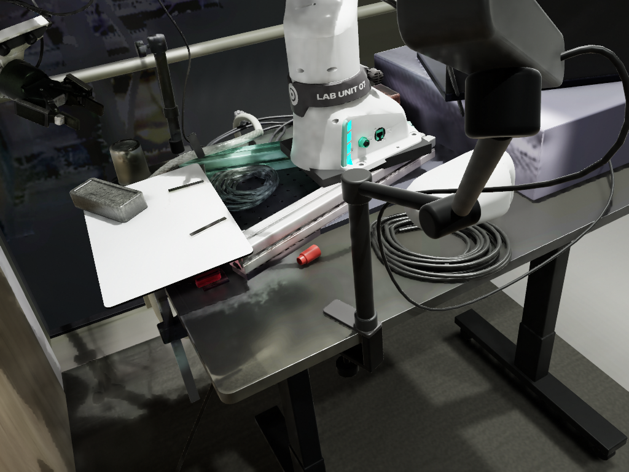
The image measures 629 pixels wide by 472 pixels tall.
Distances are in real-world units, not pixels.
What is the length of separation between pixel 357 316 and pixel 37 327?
144.3 cm

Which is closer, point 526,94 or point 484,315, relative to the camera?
point 526,94

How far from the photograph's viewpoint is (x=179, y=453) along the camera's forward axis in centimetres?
161.4

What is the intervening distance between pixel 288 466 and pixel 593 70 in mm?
1136

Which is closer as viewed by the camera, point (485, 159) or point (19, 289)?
point (485, 159)

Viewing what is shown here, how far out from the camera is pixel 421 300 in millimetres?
728

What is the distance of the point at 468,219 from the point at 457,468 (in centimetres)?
126.3

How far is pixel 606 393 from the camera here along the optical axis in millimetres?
1648

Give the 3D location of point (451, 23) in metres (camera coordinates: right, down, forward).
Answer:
(0.046, -0.071, 0.191)

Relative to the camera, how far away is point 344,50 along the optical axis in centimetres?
82.1

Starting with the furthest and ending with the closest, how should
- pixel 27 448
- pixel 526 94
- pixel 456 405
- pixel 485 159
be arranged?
pixel 456 405 → pixel 27 448 → pixel 485 159 → pixel 526 94

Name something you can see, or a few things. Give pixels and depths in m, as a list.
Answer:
- red cap (314, 250): 0.811 m
- white board (167, 236): 0.809 m
- dark grey oblong block (109, 206): 0.850 m
- black cable coil (462, 271): 0.756 m
- metal cup (125, 153): 1.032 m

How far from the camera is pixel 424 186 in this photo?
0.797 metres

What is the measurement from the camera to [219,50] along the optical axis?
66.94 inches

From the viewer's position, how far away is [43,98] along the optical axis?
1.006m

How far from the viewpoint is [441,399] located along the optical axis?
168.5 cm

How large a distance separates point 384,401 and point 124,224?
1105 millimetres

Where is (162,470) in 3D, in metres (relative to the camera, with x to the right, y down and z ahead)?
(-0.422, 0.650, 1.575)
